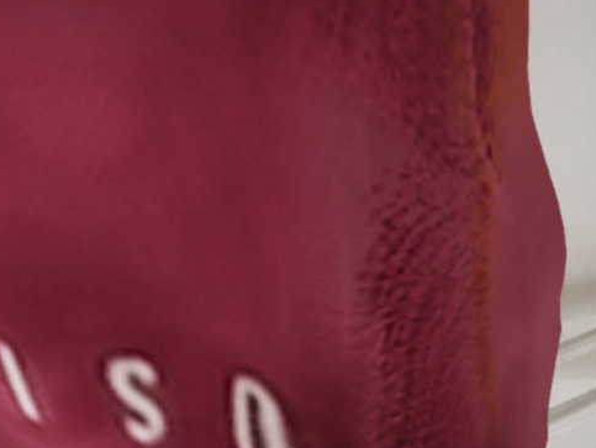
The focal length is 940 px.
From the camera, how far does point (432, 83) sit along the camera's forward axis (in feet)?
0.282

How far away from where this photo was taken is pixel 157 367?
0.096m

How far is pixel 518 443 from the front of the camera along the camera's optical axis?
0.371 ft

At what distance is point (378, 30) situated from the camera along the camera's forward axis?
0.080m

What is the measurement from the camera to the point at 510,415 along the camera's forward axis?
11.2 cm

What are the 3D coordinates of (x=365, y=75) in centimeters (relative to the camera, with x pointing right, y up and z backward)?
(0.6, 1.3, -8.1)

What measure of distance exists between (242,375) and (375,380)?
0.014m

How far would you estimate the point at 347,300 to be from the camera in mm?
88

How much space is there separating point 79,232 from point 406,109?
0.034 m

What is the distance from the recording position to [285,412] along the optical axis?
0.300 ft

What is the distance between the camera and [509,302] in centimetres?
10.5

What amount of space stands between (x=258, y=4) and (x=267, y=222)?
0.76 inches

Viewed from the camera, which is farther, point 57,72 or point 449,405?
point 449,405

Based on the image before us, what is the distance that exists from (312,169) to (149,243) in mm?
20

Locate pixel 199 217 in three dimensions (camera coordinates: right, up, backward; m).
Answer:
(-0.009, 0.001, -0.087)

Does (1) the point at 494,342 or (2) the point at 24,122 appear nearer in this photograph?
(2) the point at 24,122

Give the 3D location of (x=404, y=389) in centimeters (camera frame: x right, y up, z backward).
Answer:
(1.1, -1.7, -9.8)

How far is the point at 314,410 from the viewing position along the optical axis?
0.303 feet

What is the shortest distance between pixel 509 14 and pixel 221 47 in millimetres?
29
